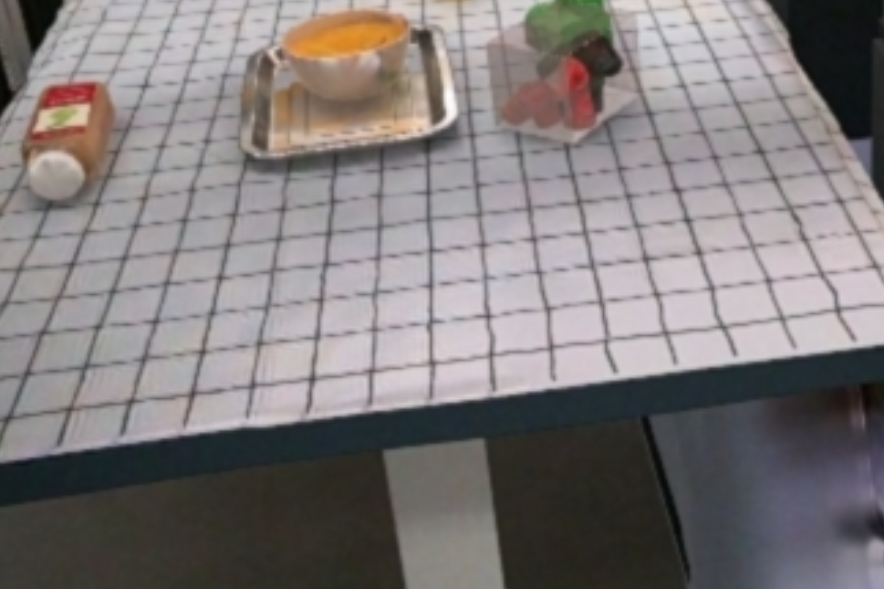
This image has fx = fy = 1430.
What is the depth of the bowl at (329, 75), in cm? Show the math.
Physical size ~ 10.7 cm
Edge pixels: (284, 54), (407, 54)
Apparent size = 407 - 284 = 123 px
Distance from the camera = focal length * physical size / apparent size = 1430 * 10.7 / 123 = 124.4 cm
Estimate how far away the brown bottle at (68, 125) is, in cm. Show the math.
Physical size ~ 6.7 cm
Edge pixels: (32, 114), (108, 139)
Apparent size = sqrt((108 - 32)**2 + (139 - 114)**2) = 80 px
Distance from the camera = focal length * physical size / apparent size = 1430 * 6.7 / 80 = 119.8 cm
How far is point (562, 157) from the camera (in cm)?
116.9
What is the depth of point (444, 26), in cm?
144.9
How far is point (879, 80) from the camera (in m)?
1.33
